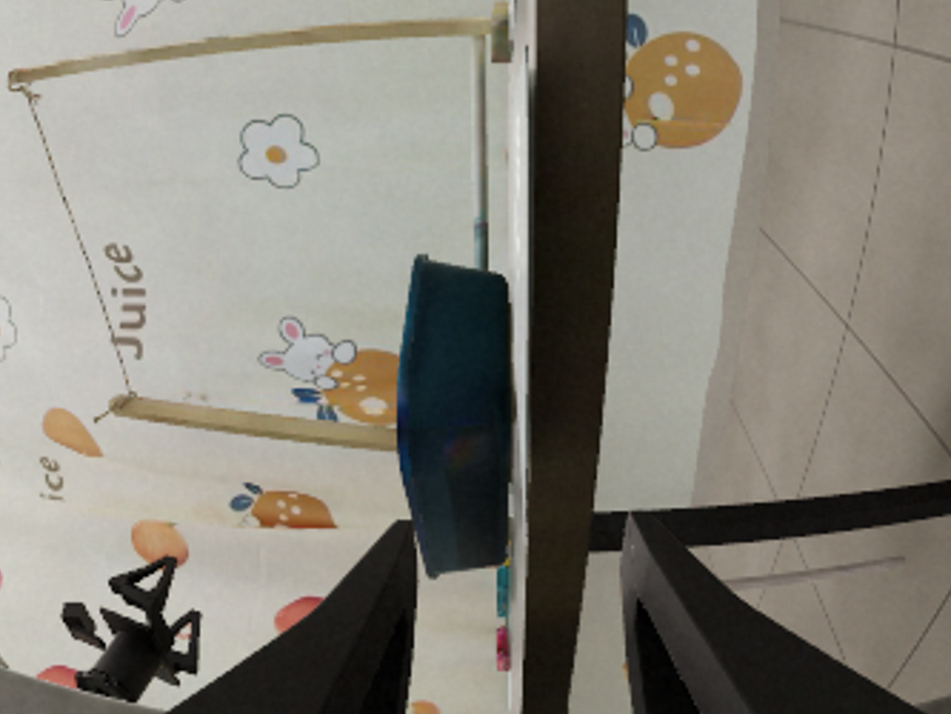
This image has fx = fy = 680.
Prompt: Determine the left-right offset of the surface at (609, 64) from the fingertips. [centimetres]
Response: Laterally, the surface at (609, 64) lies away from the gripper tips by 1.8 centimeters right.

Prompt: how far do my fingers have to go to hit the surface at (541, 581), each way
[centimetres]
Response: Measured from the fingertips in the gripper frame, the surface at (541, 581) lies 0.9 centimeters right, 7.4 centimeters down and 5.8 centimeters forward.

Prompt: image from the wrist: is it up or down to get on the surface at (609, 64)
Response: In this camera frame, the fingers aim at the surface at (609, 64) once they move up.

Prompt: Tell me how much farther the gripper must advance to line up with the surface at (609, 64). [centimetres]
Response: For the fingertips to be even with the surface at (609, 64), the arm must advance 5.2 centimeters.

